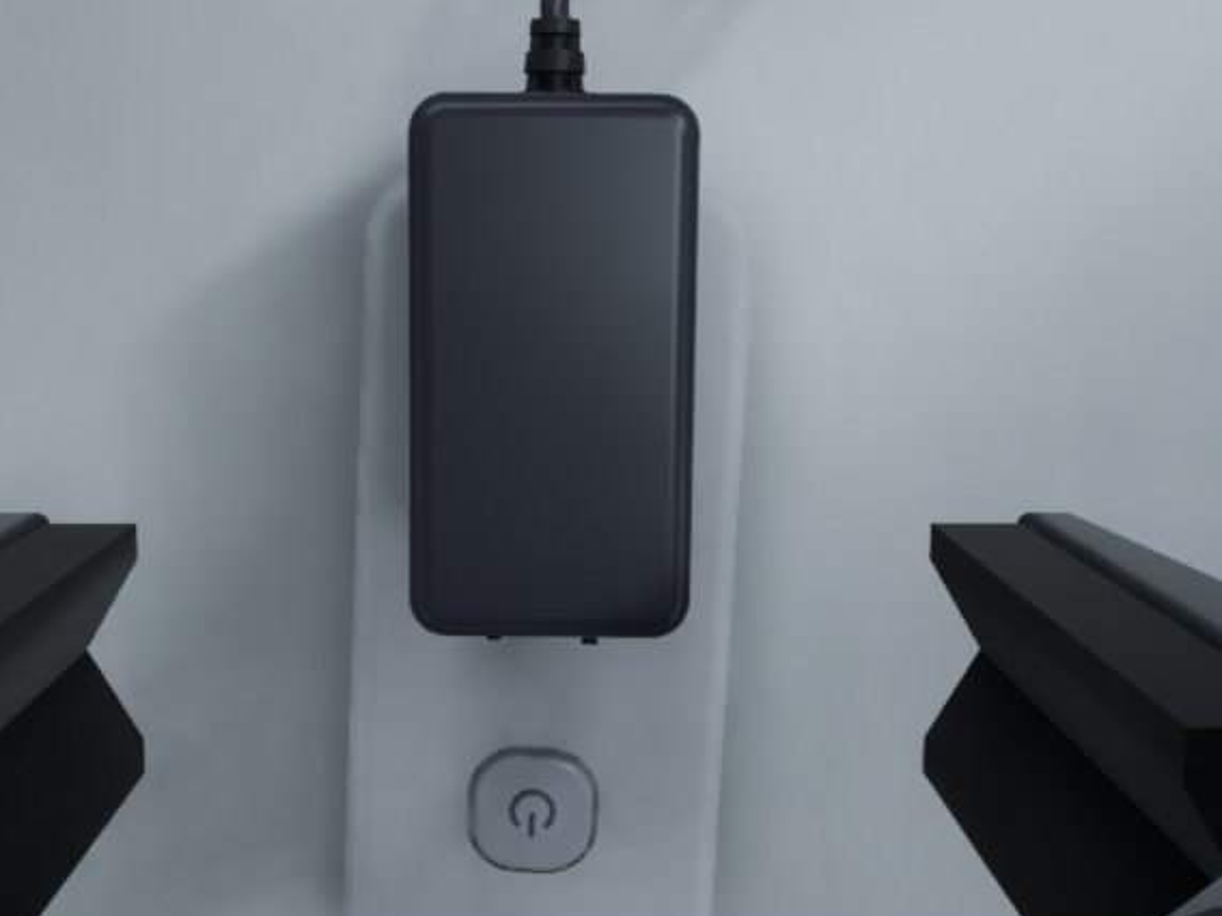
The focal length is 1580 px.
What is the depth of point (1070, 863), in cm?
10.1
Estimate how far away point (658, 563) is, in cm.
16.1
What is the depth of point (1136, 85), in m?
0.232
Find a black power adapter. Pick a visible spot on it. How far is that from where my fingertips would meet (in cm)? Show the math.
Where the fingertips would meet: at (534, 623), depth ≈ 14.2 cm
Black power adapter: at (578, 386), depth ≈ 15.9 cm
Ahead = object depth − fingertip depth = 15.9 − 14.2 = 1.7 cm
Right of the fingertips ≈ 0.4 cm
Down from the fingertips ≈ -2.2 cm
Straight-line distance = √(ahead² + right² + down²) = √(1.7² + 0.4² + (-2.2)²) = 2.8 cm
